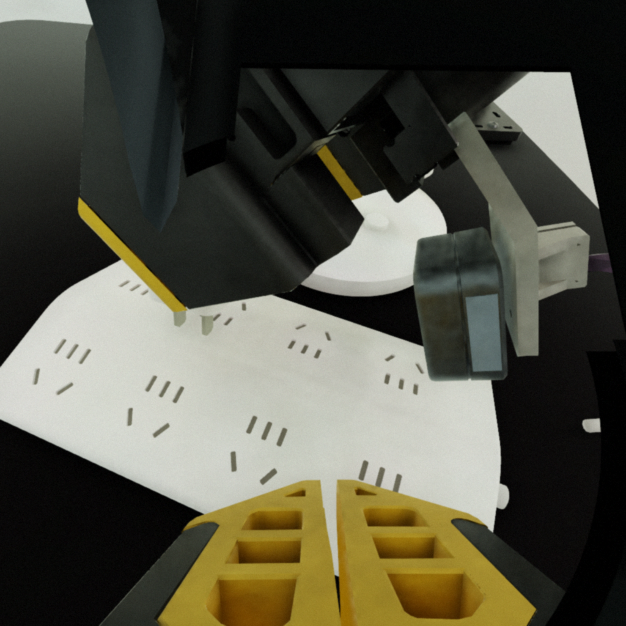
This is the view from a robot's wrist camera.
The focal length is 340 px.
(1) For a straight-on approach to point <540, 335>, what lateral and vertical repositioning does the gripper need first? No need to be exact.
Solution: 0.14 m right, 0.01 m up
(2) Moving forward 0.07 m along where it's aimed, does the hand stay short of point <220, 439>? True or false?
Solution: false
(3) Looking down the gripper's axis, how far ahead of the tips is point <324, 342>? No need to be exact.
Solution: 0.08 m
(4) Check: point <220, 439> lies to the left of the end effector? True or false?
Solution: true
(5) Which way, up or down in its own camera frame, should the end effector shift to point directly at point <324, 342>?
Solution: up
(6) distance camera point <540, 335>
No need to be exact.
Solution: 0.22 m
